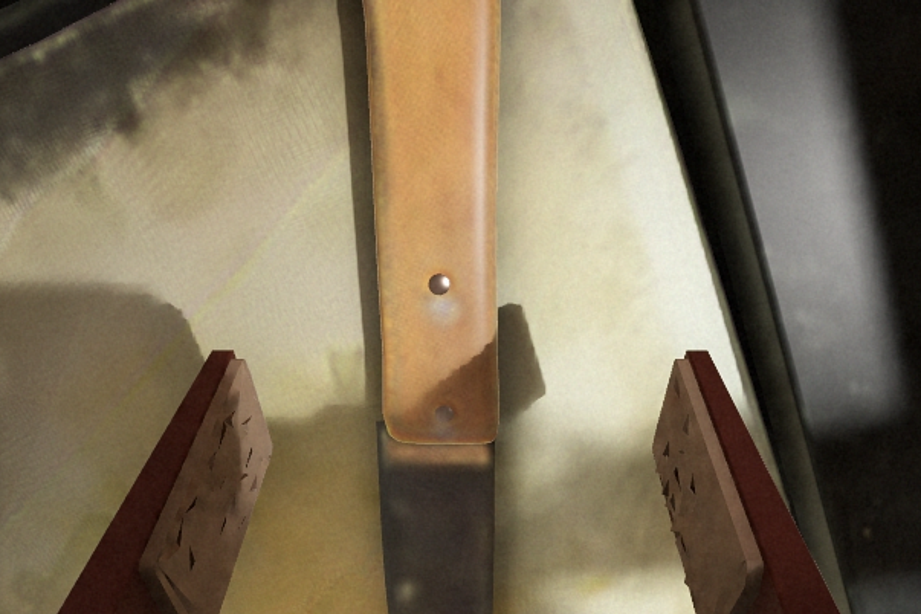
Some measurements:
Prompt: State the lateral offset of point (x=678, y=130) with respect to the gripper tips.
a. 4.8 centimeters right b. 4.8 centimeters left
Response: a.

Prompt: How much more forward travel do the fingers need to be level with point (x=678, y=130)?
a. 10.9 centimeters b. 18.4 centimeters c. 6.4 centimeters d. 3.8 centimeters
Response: c.

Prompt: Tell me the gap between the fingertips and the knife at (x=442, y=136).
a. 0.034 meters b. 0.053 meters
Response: b.

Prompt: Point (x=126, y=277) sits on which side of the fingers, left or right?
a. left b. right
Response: a.

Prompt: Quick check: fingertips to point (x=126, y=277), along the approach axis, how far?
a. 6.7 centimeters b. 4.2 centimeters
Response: b.

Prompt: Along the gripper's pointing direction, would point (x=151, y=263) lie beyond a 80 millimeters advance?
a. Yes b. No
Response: b.

